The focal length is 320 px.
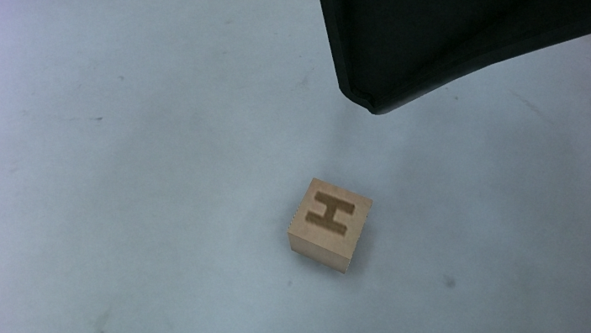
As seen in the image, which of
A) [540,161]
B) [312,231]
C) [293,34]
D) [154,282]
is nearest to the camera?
[312,231]

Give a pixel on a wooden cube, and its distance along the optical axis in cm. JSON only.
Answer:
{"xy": [319, 224], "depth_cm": 14.0}

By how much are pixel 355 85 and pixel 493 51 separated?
3.3cm

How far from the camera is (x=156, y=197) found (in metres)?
0.184

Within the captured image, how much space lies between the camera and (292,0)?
10.62 inches

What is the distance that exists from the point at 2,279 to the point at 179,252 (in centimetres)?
9.3

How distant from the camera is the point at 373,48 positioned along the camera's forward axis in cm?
6.7

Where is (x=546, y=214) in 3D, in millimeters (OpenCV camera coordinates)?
(130, 25, 167)

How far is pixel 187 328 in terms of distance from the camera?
149mm

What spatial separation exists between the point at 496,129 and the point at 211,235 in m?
0.178

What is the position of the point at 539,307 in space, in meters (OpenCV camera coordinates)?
(0.111, 0.064, 0.145)

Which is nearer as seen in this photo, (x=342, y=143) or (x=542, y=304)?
(x=542, y=304)

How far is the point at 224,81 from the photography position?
0.745 ft

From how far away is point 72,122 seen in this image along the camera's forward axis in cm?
21.6

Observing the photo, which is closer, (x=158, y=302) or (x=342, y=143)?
(x=158, y=302)

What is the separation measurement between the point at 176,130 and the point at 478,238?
7.31 inches

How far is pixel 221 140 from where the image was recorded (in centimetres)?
20.2

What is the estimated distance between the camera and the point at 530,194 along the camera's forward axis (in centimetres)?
17.3
